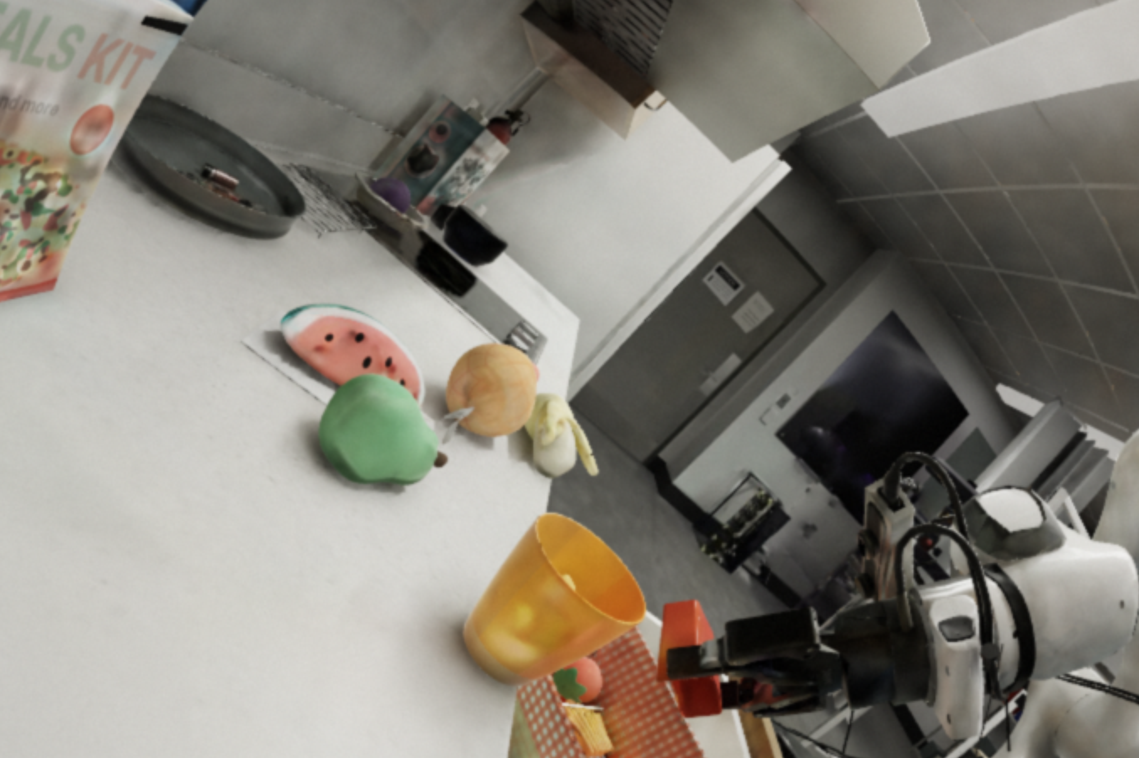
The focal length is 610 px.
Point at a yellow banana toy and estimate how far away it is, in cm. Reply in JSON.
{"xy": [552, 427], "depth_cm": 59.1}
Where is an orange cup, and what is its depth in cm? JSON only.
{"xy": [513, 649], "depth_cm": 30.2}
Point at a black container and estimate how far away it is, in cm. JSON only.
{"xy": [471, 244], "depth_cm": 113.3}
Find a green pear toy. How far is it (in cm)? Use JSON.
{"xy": [370, 427], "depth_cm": 33.1}
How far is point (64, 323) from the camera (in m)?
0.23
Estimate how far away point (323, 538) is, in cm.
29.7
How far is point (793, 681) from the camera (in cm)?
37.4
